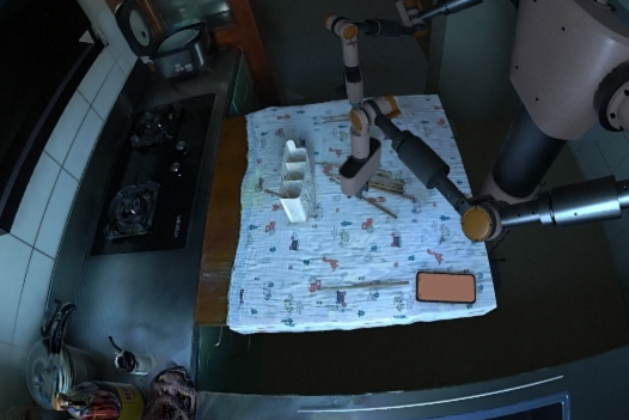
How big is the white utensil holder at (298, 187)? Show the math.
True span ≈ 22.4 cm
Edge pixels: (295, 147), (295, 223)
Apparent span = 223 - 147 = 76 px
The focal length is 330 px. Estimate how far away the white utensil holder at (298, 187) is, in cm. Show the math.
Depth = focal length * true span / apparent span = 330 * 22.4 / 76 = 97.3 cm
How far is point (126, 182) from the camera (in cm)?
119.9
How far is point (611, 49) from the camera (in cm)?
27.8
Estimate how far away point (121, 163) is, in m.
1.258
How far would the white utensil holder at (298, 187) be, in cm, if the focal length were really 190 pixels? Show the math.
Depth = focal length * true span / apparent span = 190 * 22.4 / 76 = 56.0 cm
